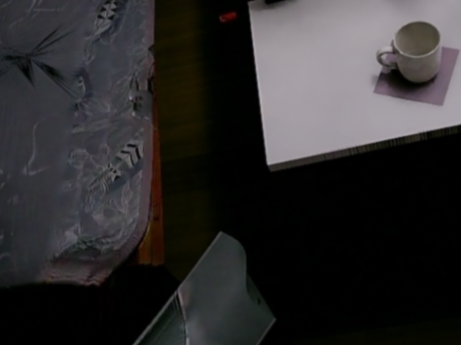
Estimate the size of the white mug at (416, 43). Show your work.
Real size: about 9.4 cm
Edge pixels: (401, 72), (428, 22)
Apparent size = sqrt((428 - 401)^2 + (72 - 22)^2) = 57 px
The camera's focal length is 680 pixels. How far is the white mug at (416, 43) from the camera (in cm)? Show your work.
Depth = focal length * real size / apparent size = 680 * 9.4 / 57 = 112.1 cm
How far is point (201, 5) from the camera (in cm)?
244.4
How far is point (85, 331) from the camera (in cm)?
188.3
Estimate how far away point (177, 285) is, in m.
1.83
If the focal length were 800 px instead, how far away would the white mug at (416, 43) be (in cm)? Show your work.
Depth = focal length * real size / apparent size = 800 * 9.4 / 57 = 131.9 cm
